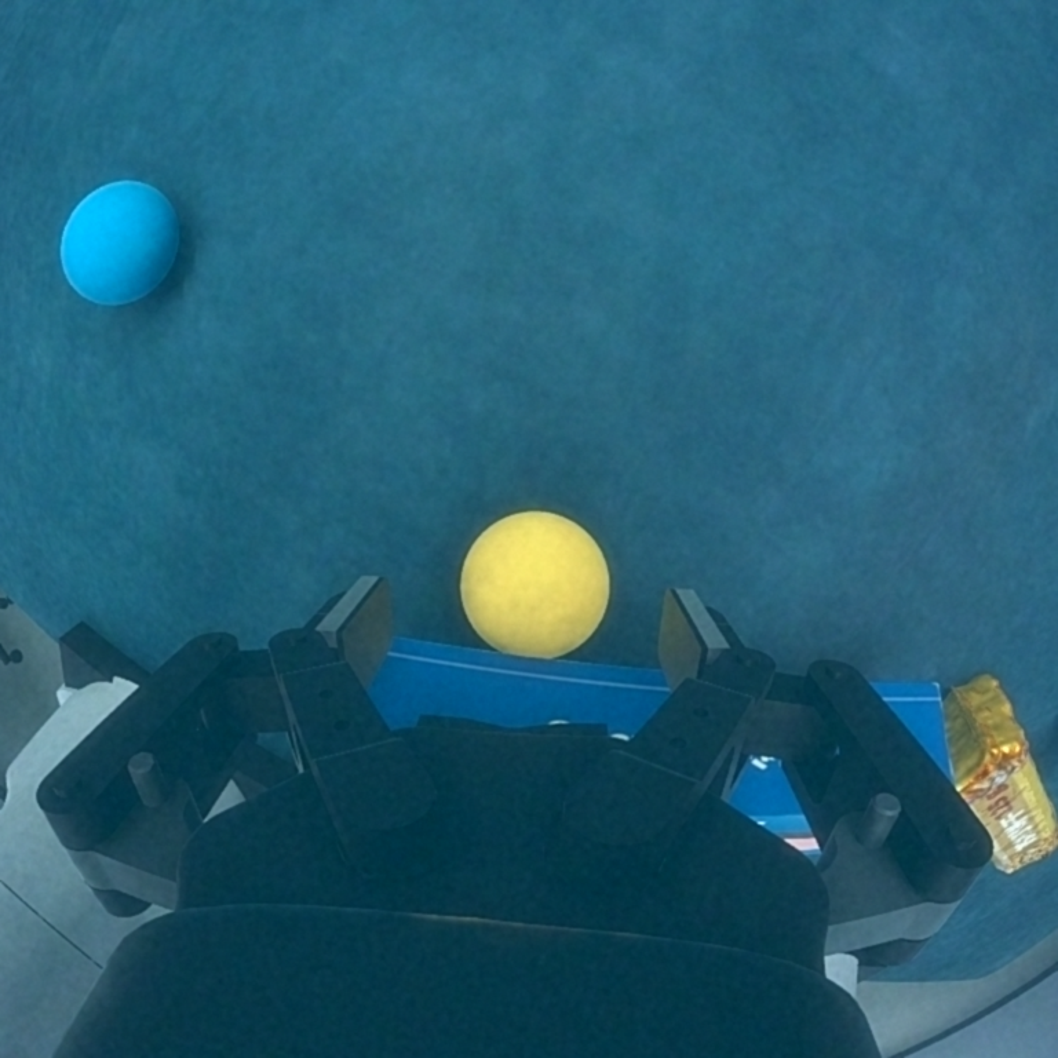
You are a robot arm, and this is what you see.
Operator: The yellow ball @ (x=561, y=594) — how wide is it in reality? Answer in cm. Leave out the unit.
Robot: 4.7
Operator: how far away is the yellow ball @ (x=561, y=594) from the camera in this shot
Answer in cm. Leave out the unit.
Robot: 15.8
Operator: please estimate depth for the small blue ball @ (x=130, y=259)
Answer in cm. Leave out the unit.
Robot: 14.0
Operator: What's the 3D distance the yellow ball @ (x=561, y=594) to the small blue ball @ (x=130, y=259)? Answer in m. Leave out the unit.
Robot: 0.190
